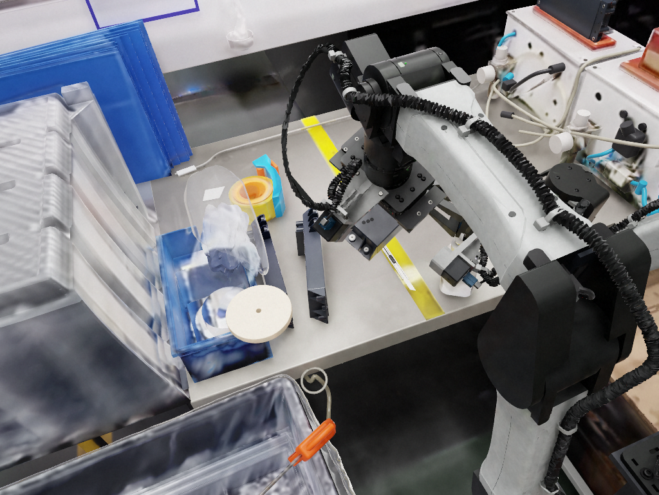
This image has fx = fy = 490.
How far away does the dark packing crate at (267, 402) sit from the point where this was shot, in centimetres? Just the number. 78.9
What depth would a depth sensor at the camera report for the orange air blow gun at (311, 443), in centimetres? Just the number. 63.5
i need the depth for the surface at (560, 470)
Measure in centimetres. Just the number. 130.4
